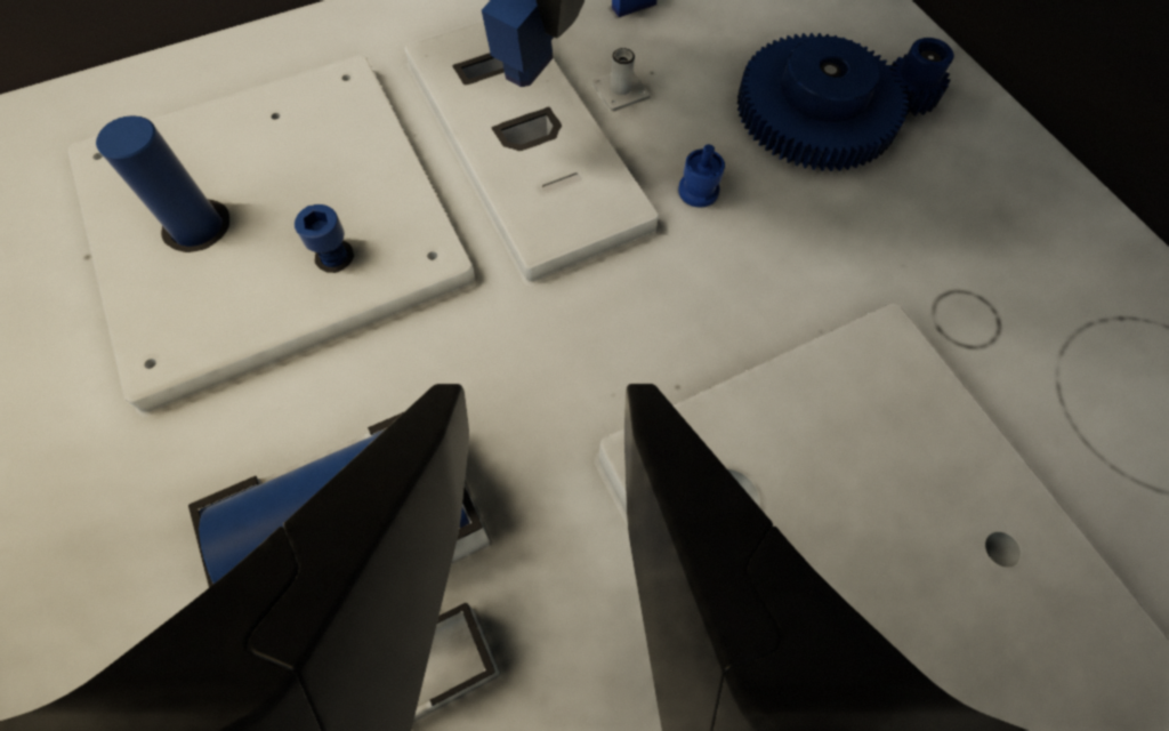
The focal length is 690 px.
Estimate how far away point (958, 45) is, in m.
0.289
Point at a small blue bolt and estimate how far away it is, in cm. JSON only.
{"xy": [321, 239], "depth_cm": 20.8}
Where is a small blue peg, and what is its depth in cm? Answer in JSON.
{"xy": [706, 162], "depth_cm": 23.6}
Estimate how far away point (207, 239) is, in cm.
22.8
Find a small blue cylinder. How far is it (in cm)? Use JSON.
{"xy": [117, 139], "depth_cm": 19.4}
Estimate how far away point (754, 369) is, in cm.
20.6
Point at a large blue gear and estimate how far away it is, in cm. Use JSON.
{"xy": [795, 89], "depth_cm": 25.2}
